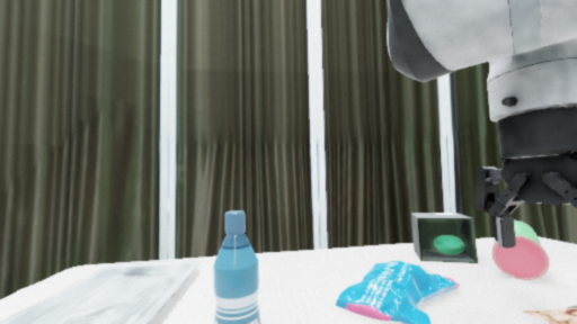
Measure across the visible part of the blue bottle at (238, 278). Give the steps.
Real size ≈ 4.2 cm
Opposite edges: (213, 279), (258, 278)
Size in pixels = √((258 - 213)² + (279 - 278)²) = 45 px
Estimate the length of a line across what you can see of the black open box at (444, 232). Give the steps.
Real size ≈ 10.7 cm
Opposite edges: (444, 212), (444, 262)
Size in pixels = 262 - 212 = 50 px
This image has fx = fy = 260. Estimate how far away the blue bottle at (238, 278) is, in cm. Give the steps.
Distance from the camera = focal length × real size / size in pixels = 260 × 4.2 / 45 = 24.3 cm
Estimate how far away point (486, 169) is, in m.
0.343
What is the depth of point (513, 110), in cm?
28.1
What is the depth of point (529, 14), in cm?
21.2
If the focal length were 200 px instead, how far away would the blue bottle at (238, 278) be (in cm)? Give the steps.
Distance from the camera = focal length × real size / size in pixels = 200 × 4.2 / 45 = 18.7 cm
